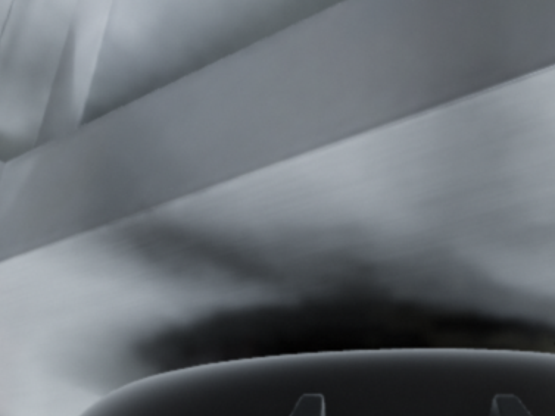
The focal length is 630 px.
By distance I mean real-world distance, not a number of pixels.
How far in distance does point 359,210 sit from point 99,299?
0.110 meters

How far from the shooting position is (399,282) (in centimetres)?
19.9

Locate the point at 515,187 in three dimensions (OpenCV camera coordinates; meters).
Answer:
(0.055, -0.005, 0.139)

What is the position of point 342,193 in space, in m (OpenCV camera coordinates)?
(0.015, -0.004, 0.146)

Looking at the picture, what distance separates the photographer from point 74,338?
0.273 m

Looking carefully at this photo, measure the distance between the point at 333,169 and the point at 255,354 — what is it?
0.174 meters

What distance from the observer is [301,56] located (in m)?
0.144

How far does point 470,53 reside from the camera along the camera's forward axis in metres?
0.113

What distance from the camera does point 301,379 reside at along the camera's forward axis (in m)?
0.188

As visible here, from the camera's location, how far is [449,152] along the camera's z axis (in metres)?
0.126

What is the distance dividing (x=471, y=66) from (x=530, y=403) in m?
0.109

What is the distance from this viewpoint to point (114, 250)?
184mm

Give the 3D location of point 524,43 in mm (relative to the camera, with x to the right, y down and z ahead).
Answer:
(44, -29, 105)

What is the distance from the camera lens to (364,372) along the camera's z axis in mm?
185

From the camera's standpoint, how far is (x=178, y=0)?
31.6 centimetres

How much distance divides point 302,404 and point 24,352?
215 mm
